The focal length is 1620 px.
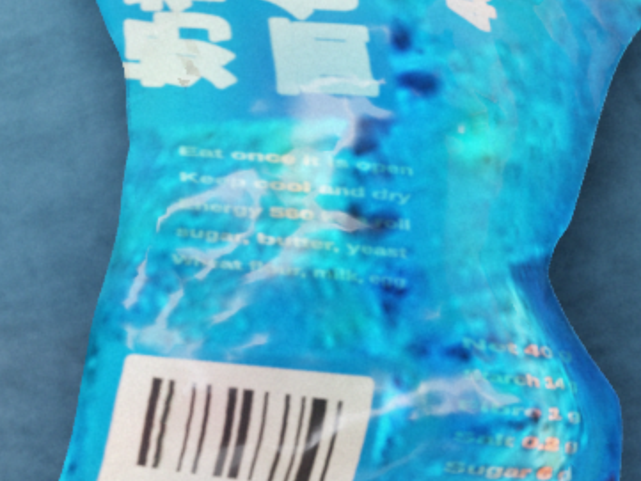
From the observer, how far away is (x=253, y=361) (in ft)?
0.872

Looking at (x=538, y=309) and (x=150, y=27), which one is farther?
(x=150, y=27)

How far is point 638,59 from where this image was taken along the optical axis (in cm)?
33.1

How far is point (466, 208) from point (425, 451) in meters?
0.042

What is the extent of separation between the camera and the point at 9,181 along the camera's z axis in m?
0.323

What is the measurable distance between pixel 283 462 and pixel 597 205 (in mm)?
96

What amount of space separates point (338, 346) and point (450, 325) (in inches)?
0.73

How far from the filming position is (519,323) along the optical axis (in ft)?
0.892

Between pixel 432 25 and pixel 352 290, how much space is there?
0.053 m

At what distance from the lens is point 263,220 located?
10.82 inches

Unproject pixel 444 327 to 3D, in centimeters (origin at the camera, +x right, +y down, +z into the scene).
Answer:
(2.0, 1.4, 26.3)

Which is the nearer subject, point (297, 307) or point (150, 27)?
point (297, 307)

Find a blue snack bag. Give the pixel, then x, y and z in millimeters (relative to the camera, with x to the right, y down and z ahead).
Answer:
(256, 346), at (-10, 17, 266)

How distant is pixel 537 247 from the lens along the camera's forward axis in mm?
287

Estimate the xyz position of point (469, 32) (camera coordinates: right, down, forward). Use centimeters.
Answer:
(2.7, -3.7, 28.8)

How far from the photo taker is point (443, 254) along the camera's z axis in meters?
0.267

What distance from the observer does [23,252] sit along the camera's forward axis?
1.048 ft
